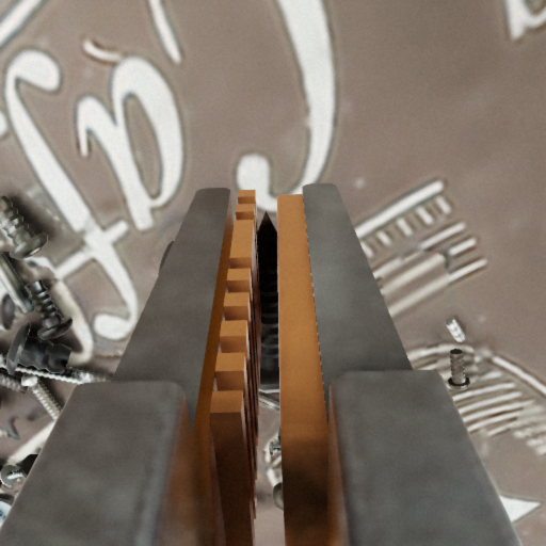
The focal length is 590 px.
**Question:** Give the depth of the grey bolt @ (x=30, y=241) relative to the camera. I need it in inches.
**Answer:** 5.0

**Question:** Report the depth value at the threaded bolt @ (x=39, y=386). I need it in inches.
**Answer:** 6.0

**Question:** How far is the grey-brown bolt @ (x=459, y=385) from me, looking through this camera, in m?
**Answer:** 0.135

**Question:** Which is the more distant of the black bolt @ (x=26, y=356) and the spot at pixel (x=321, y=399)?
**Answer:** black bolt @ (x=26, y=356)

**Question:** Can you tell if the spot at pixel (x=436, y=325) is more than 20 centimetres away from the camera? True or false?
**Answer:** False.

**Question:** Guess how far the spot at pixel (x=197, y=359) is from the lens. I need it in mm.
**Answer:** 42

